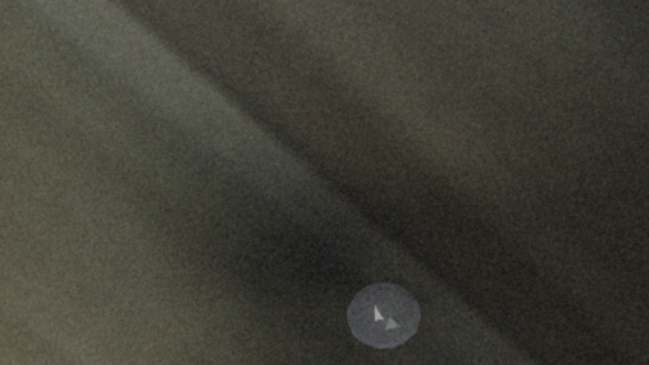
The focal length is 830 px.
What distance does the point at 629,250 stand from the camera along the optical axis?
0.13 meters

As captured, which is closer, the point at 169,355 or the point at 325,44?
the point at 325,44

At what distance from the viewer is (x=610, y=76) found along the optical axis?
11.5 cm

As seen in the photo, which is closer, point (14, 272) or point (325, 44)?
point (325, 44)

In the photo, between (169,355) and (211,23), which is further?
(169,355)

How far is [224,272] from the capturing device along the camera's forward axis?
136mm

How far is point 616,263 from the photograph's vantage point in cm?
13.2

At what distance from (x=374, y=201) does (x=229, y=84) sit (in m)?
0.03

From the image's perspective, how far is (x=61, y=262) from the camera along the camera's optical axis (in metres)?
0.14

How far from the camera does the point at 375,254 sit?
0.435 feet

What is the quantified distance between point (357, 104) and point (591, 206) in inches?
1.58

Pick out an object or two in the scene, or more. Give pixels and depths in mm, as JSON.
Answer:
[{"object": "clear gemstone", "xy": [380, 320], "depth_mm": 130}]

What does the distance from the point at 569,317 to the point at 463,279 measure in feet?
0.07

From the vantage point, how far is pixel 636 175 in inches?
4.84

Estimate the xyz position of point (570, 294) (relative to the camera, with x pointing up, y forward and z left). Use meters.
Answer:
(-0.018, 0.135, -0.041)

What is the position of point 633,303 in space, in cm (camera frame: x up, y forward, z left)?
(-2.0, 13.6, -5.1)

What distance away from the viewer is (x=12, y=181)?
12.8cm
